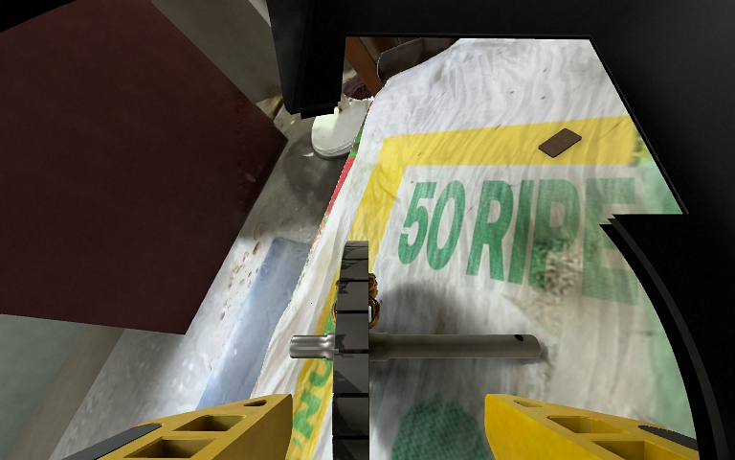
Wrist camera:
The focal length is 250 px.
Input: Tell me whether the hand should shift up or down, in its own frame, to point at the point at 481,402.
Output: Down.
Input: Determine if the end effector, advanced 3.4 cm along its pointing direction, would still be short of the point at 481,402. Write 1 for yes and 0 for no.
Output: 1
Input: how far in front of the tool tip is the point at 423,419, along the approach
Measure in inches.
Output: About 3.2 in.
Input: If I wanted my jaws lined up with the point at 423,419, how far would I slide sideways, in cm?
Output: 3.0 cm right.
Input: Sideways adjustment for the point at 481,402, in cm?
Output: 6.4 cm right.
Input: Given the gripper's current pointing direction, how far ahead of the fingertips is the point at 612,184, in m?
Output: About 0.091 m.
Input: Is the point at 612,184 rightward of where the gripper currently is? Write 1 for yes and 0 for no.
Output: 1
